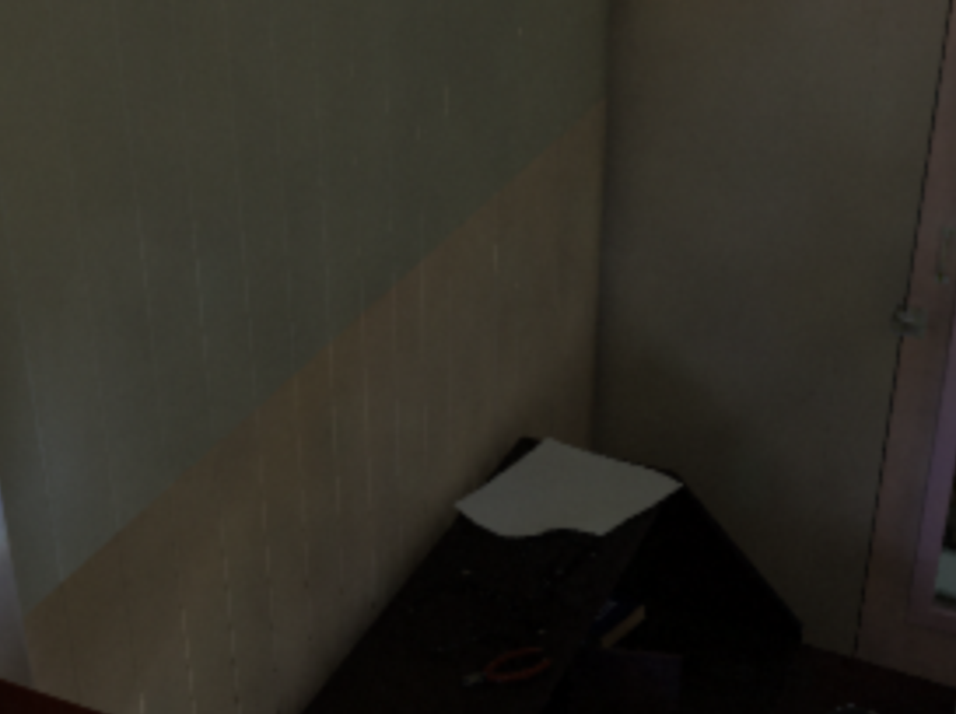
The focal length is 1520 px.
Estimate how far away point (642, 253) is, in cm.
277.2
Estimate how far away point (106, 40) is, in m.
1.311
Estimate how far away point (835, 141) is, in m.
2.561
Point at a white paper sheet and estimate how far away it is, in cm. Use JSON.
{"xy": [534, 481], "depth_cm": 237.5}
